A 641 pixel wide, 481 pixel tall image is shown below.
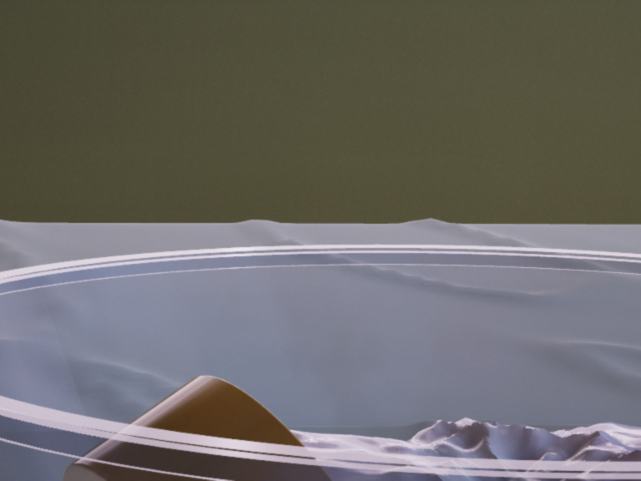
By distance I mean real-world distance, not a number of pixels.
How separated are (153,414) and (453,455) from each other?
11.8 centimetres

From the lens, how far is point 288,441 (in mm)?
532

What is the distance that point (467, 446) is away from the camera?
0.648m

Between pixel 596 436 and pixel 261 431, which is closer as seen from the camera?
pixel 261 431

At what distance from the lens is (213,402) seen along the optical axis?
54.5 centimetres

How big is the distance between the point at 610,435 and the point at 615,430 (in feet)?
0.052

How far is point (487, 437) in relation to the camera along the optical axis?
0.646 meters

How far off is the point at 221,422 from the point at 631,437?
17.9 centimetres

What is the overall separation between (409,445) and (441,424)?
0.065 ft

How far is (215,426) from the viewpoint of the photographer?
537 mm

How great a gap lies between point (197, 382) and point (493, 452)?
11.7cm

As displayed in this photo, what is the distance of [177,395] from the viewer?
1.828 feet

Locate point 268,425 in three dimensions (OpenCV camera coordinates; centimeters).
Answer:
(-1.2, 4.4, 53.5)

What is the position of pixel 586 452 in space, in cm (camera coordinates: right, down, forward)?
(7.4, 5.9, 63.3)

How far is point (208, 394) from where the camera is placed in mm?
548

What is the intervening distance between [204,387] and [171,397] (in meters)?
0.011

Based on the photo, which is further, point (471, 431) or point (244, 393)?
point (471, 431)

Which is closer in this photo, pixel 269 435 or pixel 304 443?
pixel 269 435

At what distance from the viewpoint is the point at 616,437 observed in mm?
667

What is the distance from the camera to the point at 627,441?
26.18 inches

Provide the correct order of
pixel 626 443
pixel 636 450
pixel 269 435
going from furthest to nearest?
pixel 626 443, pixel 636 450, pixel 269 435

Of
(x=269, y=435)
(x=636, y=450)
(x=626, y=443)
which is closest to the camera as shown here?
(x=269, y=435)

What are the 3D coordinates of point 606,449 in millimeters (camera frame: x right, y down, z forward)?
(80, 59, 634)
